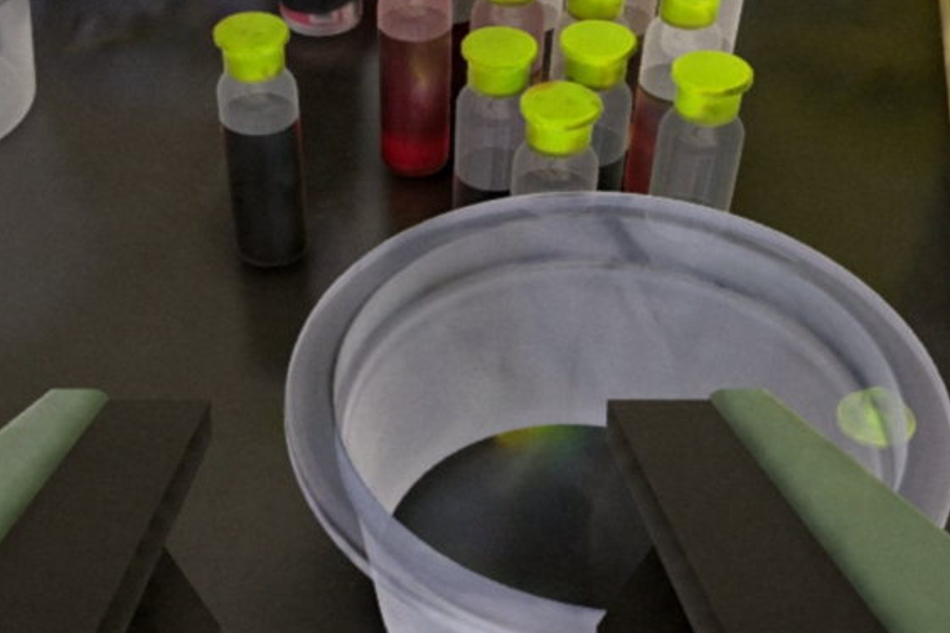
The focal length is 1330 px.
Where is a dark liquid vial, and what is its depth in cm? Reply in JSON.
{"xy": [275, 174], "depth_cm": 30.3}
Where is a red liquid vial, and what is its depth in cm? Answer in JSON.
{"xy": [425, 32], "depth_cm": 31.9}
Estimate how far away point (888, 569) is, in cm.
6.6
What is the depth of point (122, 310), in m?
0.311
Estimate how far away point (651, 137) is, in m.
0.324
